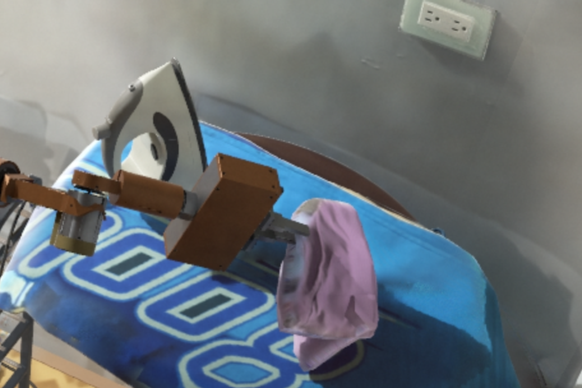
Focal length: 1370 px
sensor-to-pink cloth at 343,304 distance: 177 cm.
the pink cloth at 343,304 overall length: 21 cm.
